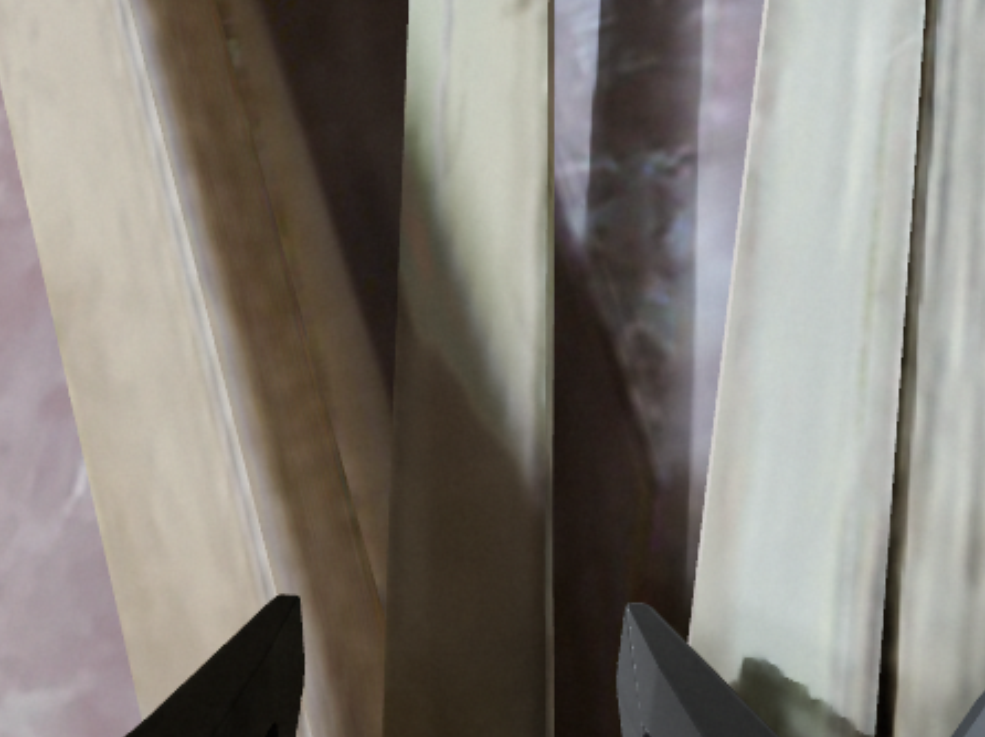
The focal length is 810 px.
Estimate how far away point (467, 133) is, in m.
0.139
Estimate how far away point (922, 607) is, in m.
0.152
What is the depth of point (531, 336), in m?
0.131
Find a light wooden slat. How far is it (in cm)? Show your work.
Pixel: (493, 413)
Edges: (397, 304), (553, 304)
Apparent size = 553 - 397 = 156 px
Actual size ≈ 2.7 cm
Depth = focal length × actual size / apparent size = 810 × 2.7 / 156 = 14.0 cm
